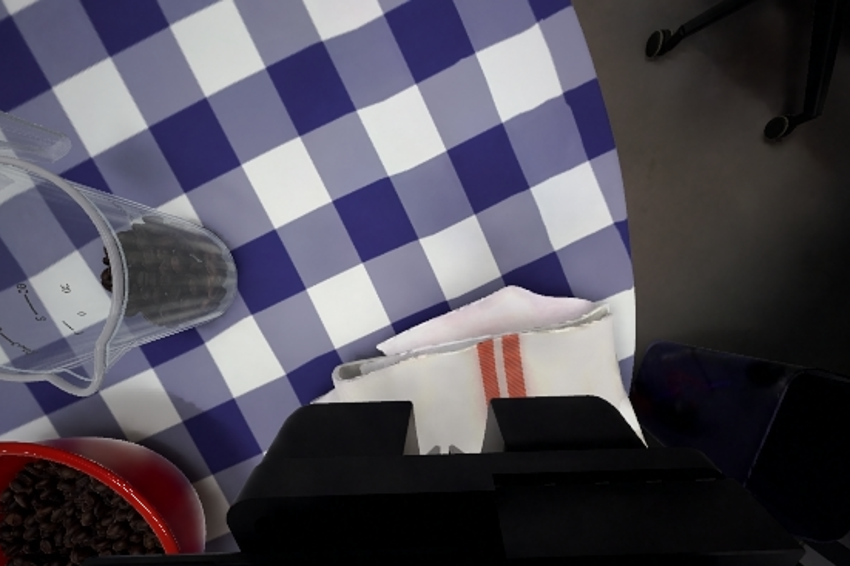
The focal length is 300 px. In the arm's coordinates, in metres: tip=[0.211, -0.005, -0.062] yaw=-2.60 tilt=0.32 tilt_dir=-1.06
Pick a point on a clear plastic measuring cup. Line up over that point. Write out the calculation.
Clear plastic measuring cup: pixel (2, 201)
Where the gripper would land: (441, 422)
Gap right in the picture ≈ -0.182 m
Gap up in the picture ≈ 0.124 m
Picture right, in the arm's axes = (cos(yaw), sin(yaw)) = (cos(-2.60), sin(-2.60)) = (-0.857, -0.516)
Picture up, in the arm's axes = (-sin(yaw), cos(yaw)) = (0.516, -0.857)
Move = gap right · picture right + gap up · picture up = -0.182 · (-0.857, -0.516) + 0.124 · (0.516, -0.857) = (0.220, -0.012) m
Target = tip + move = (0.211, -0.005) + (0.220, -0.012) = (0.431, -0.017) m
Length of the move = √(0.220² + (-0.012)²) = 0.220 m
Lined up already (within 0.02 m)? 0.220 ≥ 0.02, so no
